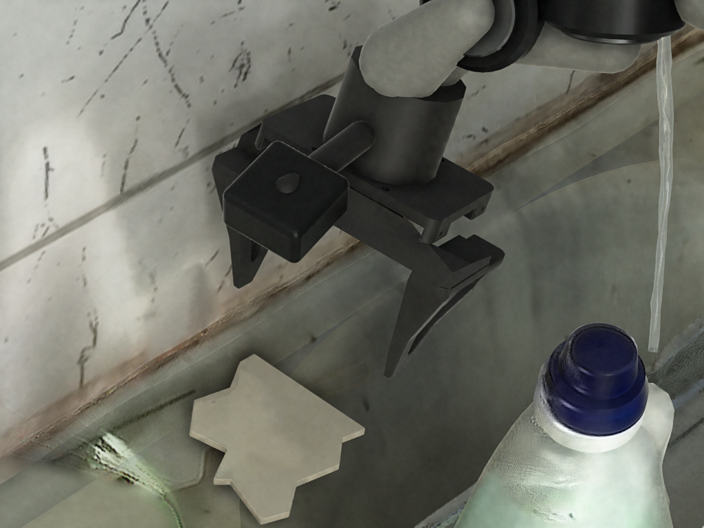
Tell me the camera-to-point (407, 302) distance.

Point (407, 302) lies at roughly 943 mm from the camera.

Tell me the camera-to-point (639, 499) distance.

Point (639, 499) lies at roughly 937 mm from the camera.

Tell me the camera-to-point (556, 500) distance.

Point (556, 500) lies at roughly 918 mm from the camera.

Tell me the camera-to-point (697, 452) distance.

Point (697, 452) lies at roughly 1147 mm from the camera.

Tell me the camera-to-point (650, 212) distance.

Point (650, 212) lies at roughly 1238 mm from the camera.

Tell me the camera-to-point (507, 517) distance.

Point (507, 517) lies at roughly 934 mm from the camera.

